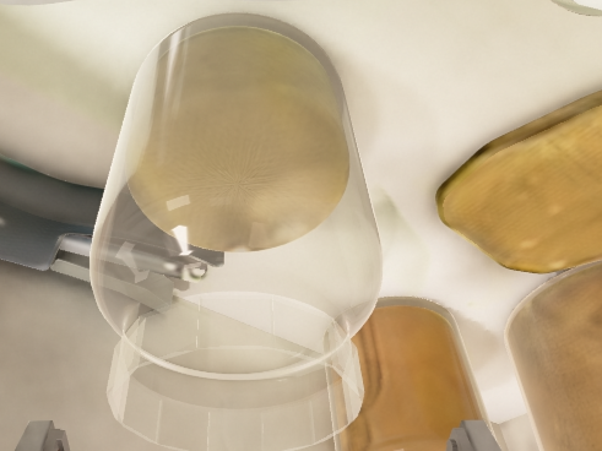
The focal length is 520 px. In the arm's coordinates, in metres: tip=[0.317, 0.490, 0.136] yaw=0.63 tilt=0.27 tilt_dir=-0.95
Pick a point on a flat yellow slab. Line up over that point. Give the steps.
Flat yellow slab: at (558, 175)
Where the gripper would land: (250, 193)
Offset right in the image ≈ 0.131 m
Offset up in the image ≈ -0.025 m (measured in the arm's xy plane; from this camera angle, the point appears above the landing spot)
Image right, in the arm's axes = (cos(yaw), sin(yaw)) = (cos(0.63), sin(0.63)) = (0.808, 0.589)
Image up, in the arm's axes = (-sin(yaw), cos(yaw)) = (-0.589, 0.808)
Move = offset right × image right + offset up × image up = 0.131 × (0.808, 0.589) + (-0.025) × (-0.589, 0.808) = (0.121, 0.057) m
Goal = tip + move = (0.317, 0.490) + (0.121, 0.057) = (0.438, 0.547) m
Distance to move = √(0.121² + 0.057²) = 0.134 m
Lined up before moving (within 0.02 m)? 0.134 ≥ 0.02, so no
